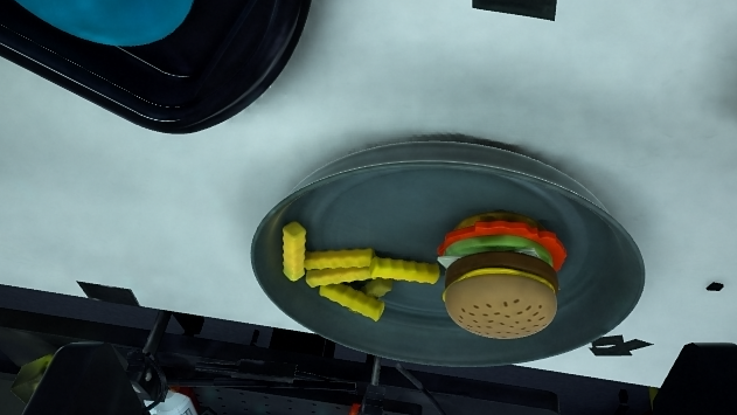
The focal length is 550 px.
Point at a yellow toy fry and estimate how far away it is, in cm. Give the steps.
Position in the image: (409, 269)
Opposite edges: (369, 266), (440, 274)
Apparent span = √((440 - 369)² + (274 - 266)²) = 71 px
True span ≈ 5.1 cm
Distance from the camera = focal length × true span / apparent span = 550 × 5.1 / 71 = 39.5 cm
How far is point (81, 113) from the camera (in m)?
0.324
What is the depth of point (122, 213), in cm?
40.1
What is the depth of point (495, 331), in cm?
32.9
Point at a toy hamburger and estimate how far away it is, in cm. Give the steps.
Position in the image: (487, 275)
Opposite edges: (502, 211), (502, 338)
Apparent span = 338 - 211 = 127 px
True span ≈ 7.7 cm
Distance from the camera = focal length × true span / apparent span = 550 × 7.7 / 127 = 33.3 cm
